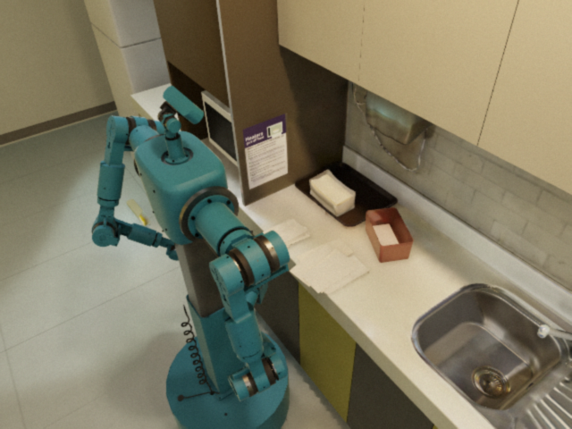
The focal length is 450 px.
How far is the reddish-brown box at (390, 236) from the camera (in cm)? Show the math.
Real size ≈ 22.9 cm
Edge pixels: (378, 209), (400, 259)
Size in the image = √((400 - 378)² + (259 - 209)²) = 55 px
Distance = focal length × real size / size in the image = 450 × 22.9 / 55 = 187.4 cm
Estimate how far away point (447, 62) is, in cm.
109.9
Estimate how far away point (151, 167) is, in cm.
125.0
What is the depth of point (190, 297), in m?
1.68
